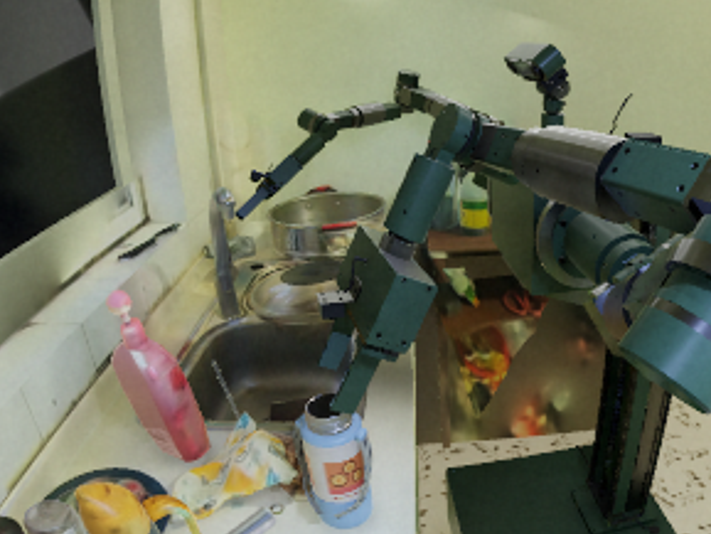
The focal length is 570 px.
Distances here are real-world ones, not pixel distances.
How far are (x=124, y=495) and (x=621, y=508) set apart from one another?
3.720 feet

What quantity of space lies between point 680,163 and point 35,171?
42.23 inches

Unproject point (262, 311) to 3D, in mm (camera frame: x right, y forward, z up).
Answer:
(-203, 1234, -96)

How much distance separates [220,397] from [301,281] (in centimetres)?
31.2

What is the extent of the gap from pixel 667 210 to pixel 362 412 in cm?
65.0

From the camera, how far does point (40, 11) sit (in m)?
0.953

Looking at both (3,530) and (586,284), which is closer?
(3,530)

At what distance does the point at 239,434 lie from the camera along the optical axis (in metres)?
0.815

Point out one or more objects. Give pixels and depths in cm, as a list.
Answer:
- yellow print dish cloth (202,488): 73.2 cm

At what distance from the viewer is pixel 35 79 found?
96.5cm

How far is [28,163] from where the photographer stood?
3.150 ft

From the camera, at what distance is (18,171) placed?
93.0 cm

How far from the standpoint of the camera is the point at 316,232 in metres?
1.437

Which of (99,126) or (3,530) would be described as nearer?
(3,530)

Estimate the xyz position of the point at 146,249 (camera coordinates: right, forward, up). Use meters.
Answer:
(-0.460, 1.206, 0.034)

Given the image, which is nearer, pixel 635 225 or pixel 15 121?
pixel 635 225

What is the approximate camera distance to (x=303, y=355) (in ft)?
3.996

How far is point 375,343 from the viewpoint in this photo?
1.677ft
